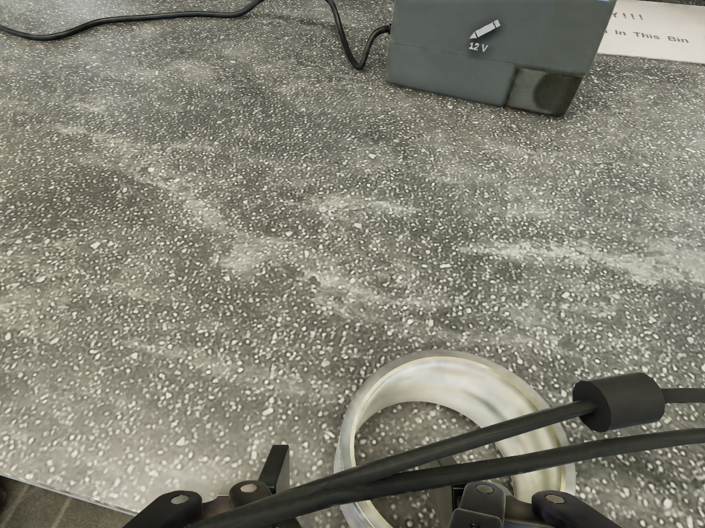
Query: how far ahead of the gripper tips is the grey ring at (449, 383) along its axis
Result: That'd be 2.6cm.
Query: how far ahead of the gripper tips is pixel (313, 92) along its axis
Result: That'd be 20.7cm.
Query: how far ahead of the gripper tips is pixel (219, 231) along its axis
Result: That'd be 11.5cm.
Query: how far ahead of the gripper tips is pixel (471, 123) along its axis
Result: That'd be 18.4cm.
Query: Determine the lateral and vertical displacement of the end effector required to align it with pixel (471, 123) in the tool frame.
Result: Shift 10.5cm right and 20.7cm up.
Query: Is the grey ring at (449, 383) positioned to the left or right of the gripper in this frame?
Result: Right, that's it.
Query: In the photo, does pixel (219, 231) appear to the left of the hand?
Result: yep
